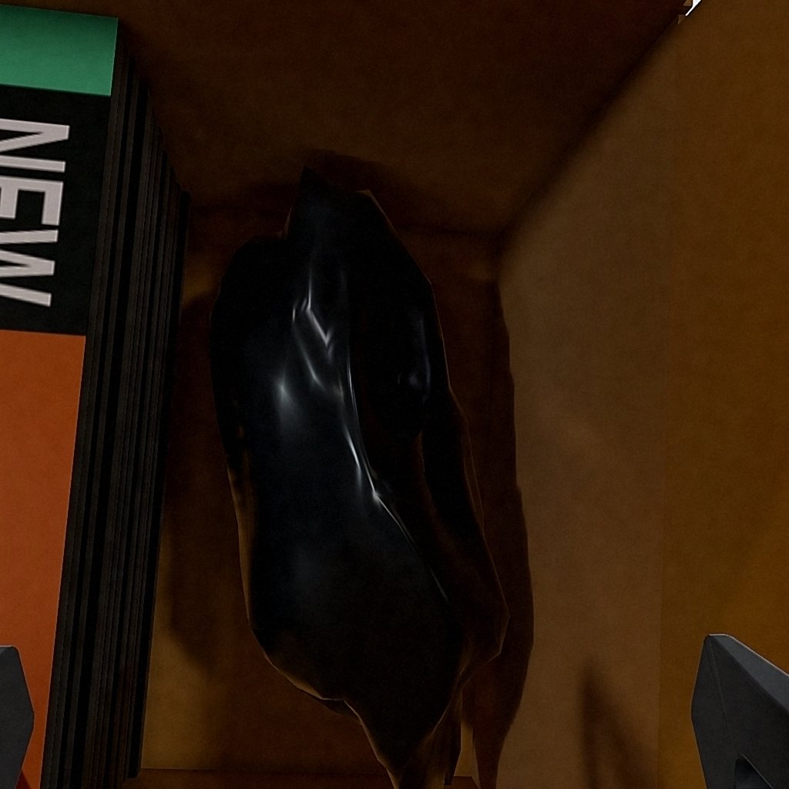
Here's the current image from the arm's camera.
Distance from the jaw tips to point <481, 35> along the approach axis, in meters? 0.191 meters
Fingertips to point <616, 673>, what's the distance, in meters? 0.155 meters
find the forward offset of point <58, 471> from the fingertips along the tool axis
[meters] 0.120 meters
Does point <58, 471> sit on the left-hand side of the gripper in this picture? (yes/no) yes
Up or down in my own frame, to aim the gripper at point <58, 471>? down
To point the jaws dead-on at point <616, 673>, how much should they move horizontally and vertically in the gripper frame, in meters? right by 0.067 meters, down by 0.097 meters
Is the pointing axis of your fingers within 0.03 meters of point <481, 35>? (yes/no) no
